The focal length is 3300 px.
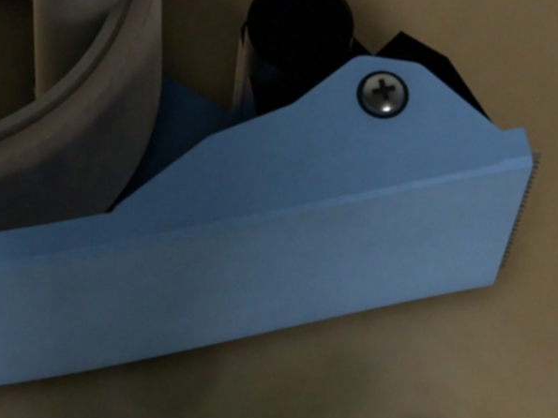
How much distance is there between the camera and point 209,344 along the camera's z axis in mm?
551

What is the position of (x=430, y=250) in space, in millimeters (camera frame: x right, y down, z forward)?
(25, 7, 536)

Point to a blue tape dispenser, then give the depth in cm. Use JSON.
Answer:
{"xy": [372, 171], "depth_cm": 50.7}

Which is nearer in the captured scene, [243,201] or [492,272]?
[243,201]

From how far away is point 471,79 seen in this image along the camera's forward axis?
575mm

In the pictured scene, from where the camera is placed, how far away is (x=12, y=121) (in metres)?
0.509

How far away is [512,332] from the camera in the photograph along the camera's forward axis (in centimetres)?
55.7

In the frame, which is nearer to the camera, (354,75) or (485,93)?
(354,75)

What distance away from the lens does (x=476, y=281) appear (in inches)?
21.84

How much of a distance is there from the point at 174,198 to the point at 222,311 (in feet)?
0.130

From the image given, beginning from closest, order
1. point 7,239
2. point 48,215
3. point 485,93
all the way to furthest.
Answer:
point 7,239
point 48,215
point 485,93

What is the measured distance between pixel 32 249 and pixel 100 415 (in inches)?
2.25

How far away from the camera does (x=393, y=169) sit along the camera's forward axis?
507 mm

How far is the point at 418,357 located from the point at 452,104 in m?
0.060

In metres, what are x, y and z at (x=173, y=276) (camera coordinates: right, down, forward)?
(-0.016, 0.011, 0.516)

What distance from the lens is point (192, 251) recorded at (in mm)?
508

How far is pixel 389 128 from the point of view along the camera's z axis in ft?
1.671
